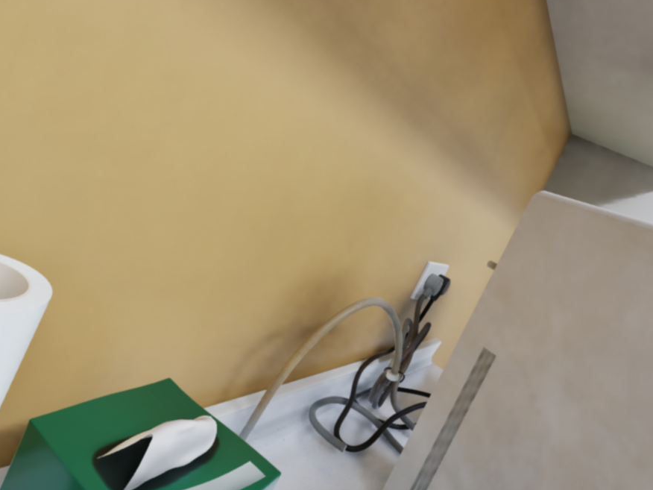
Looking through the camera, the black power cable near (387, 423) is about 693 mm away.
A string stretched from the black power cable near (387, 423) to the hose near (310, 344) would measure 259 mm.
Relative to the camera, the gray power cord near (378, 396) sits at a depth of 778 mm.
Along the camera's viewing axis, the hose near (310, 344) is 498 mm out.
